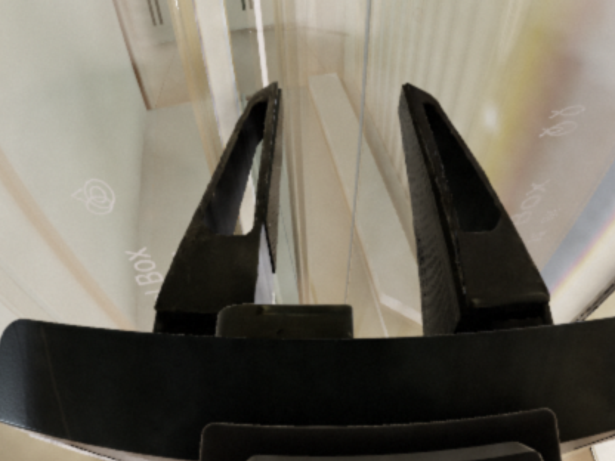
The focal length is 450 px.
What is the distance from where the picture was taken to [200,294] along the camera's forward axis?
7.1 centimetres

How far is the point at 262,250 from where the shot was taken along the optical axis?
81 millimetres

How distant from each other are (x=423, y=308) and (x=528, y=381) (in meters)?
0.042

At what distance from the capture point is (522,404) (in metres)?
0.051

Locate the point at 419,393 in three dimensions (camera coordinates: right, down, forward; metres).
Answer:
(0.014, 0.021, 0.053)

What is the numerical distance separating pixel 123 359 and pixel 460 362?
4.4 cm

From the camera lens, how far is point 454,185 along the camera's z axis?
10.1 cm

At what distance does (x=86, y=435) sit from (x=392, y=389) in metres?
0.040

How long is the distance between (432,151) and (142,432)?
0.253 ft

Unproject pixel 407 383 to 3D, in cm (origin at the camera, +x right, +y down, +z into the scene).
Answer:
(1.2, 1.9, 5.4)

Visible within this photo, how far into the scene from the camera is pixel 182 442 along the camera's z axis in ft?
0.163

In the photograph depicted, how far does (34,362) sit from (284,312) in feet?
0.123

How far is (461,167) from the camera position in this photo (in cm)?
9.6

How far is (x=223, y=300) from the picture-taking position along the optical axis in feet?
0.230

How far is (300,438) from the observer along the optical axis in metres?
0.041

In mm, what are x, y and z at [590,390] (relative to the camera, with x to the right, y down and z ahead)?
(38, 23, 51)

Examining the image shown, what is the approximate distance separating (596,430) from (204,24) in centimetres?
10.8

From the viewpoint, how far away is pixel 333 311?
6.1 centimetres
